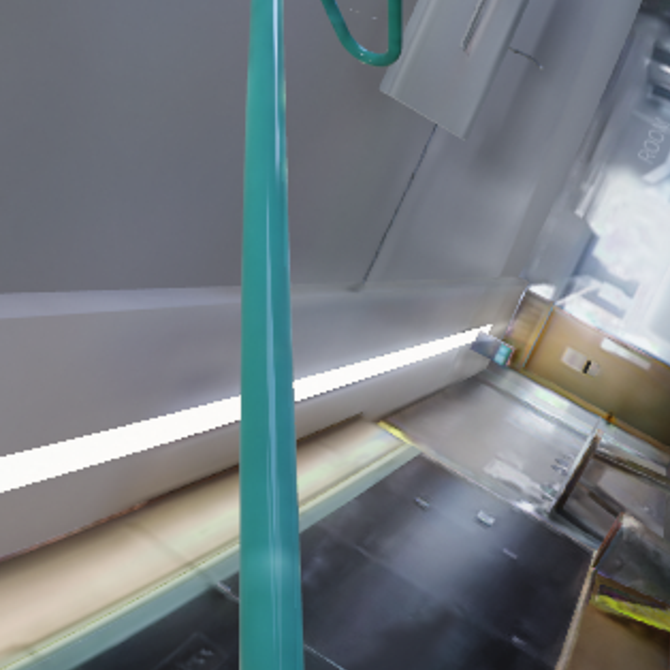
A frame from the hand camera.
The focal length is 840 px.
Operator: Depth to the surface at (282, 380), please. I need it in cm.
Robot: 13.0 cm.
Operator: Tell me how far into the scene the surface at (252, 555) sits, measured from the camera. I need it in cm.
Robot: 11.2 cm.
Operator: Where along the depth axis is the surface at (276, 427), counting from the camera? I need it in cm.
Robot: 12.4 cm.
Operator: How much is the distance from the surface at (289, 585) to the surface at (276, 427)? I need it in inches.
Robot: 1.0 in.
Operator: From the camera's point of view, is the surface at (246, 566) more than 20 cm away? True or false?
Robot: False.
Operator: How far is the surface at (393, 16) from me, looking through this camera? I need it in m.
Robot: 0.446 m.
